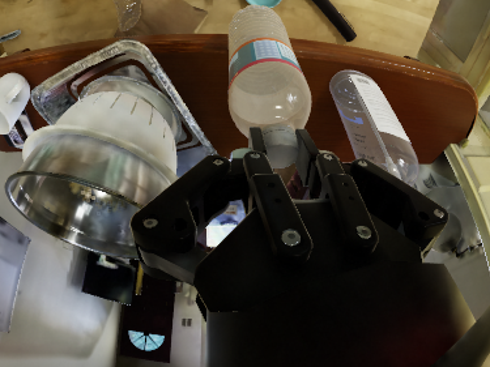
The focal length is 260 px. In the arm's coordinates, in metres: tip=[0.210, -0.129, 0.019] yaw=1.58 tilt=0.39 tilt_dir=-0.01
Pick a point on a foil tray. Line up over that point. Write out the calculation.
Foil tray: at (54, 94)
Where the gripper would land: (265, 70)
Gap right in the picture ≈ -0.343 m
Gap up in the picture ≈ -0.111 m
Picture right, in the arm's axes = (cos(yaw), sin(yaw)) = (cos(1.58), sin(1.58)) = (-0.009, 1.000)
Picture up, in the arm's axes = (-sin(yaw), cos(yaw)) = (-1.000, -0.009)
Move = gap right * picture right + gap up * picture up = -0.343 * (-0.009, 1.000) + (-0.111) * (-1.000, -0.009) = (0.114, -0.342) m
New position = tip + move = (0.210, -0.129) + (0.114, -0.342) = (0.324, -0.471) m
Length of the move = sqrt(0.114^2 + (-0.342)^2) = 0.360 m
Lined up before the move (within 0.02 m)? 0.360 >= 0.02, so no
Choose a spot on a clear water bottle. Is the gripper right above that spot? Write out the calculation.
Clear water bottle: at (265, 79)
Where the gripper would land: (265, 70)
Gap right in the picture ≈ -0.008 m
Gap up in the picture ≈ 0.029 m (as if seen from straight overhead; perspective puts the point's pixel below the landing spot)
Picture right, in the arm's axes = (cos(yaw), sin(yaw)) = (cos(1.58), sin(1.58)) = (-0.009, 1.000)
Picture up, in the arm's axes = (-sin(yaw), cos(yaw)) = (-1.000, -0.009)
Move = gap right * picture right + gap up * picture up = -0.008 * (-0.009, 1.000) + 0.029 * (-1.000, -0.009) = (-0.029, -0.008) m
New position = tip + move = (0.210, -0.129) + (-0.029, -0.008) = (0.181, -0.137) m
Length of the move = sqrt((-0.029)^2 + (-0.008)^2) = 0.030 m
Lined up (within 0.02 m)? 0.030 >= 0.02, so no
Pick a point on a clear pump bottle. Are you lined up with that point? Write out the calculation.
Clear pump bottle: at (370, 120)
Where the gripper would land: (265, 70)
Gap right in the picture ≈ 0.145 m
Gap up in the picture ≈ -0.071 m
Picture right, in the arm's axes = (cos(yaw), sin(yaw)) = (cos(1.58), sin(1.58)) = (-0.009, 1.000)
Picture up, in the arm's axes = (-sin(yaw), cos(yaw)) = (-1.000, -0.009)
Move = gap right * picture right + gap up * picture up = 0.145 * (-0.009, 1.000) + (-0.071) * (-1.000, -0.009) = (0.070, 0.146) m
New position = tip + move = (0.210, -0.129) + (0.070, 0.146) = (0.280, 0.017) m
Length of the move = sqrt(0.070^2 + 0.146^2) = 0.162 m
Lined up (within 0.02 m)? 0.162 >= 0.02, so no
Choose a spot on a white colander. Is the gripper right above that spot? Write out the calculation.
White colander: at (119, 126)
Where the gripper would land: (265, 70)
Gap right in the picture ≈ -0.166 m
Gap up in the picture ≈ -0.087 m
Picture right, in the arm's axes = (cos(yaw), sin(yaw)) = (cos(1.58), sin(1.58)) = (-0.009, 1.000)
Picture up, in the arm's axes = (-sin(yaw), cos(yaw)) = (-1.000, -0.009)
Move = gap right * picture right + gap up * picture up = -0.166 * (-0.009, 1.000) + (-0.087) * (-1.000, -0.009) = (0.088, -0.165) m
New position = tip + move = (0.210, -0.129) + (0.088, -0.165) = (0.298, -0.294) m
Length of the move = sqrt(0.088^2 + (-0.165)^2) = 0.187 m
Lined up (within 0.02 m)? 0.187 >= 0.02, so no
